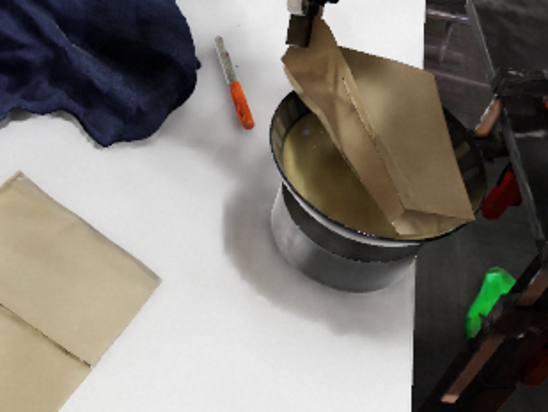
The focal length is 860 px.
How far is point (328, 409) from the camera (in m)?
0.735
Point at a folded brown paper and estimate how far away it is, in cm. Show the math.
Location: (415, 173)
Edges: (316, 16), (464, 223)
Size in pixels = sqrt((464 - 316)^2 + (223 - 16)^2) = 254 px
Actual size: about 22.0 cm
Distance from the camera = focal length * actual size / size in pixels = 860 * 22.0 / 254 = 74.5 cm
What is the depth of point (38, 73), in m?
0.829
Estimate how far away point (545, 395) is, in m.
1.705
